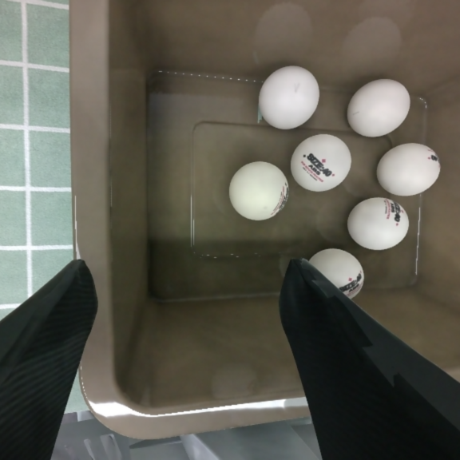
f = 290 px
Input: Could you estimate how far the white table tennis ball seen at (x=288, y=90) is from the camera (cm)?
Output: 18.7 centimetres
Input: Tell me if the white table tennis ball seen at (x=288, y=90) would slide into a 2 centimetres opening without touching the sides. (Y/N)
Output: N
